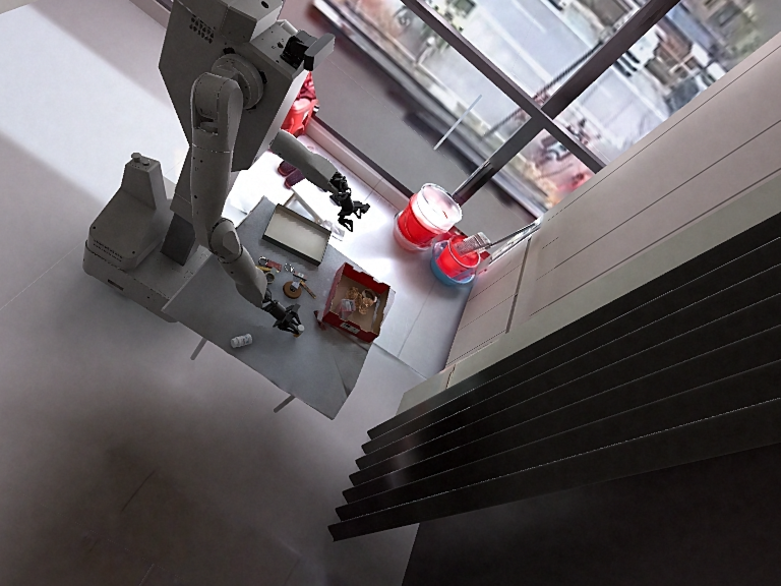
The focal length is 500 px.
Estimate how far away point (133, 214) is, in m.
2.116
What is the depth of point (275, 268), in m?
2.216
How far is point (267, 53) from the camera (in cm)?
144.2
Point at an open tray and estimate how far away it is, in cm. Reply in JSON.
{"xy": [294, 230], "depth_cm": 240.4}
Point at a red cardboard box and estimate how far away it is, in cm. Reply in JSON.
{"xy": [340, 285], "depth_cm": 239.3}
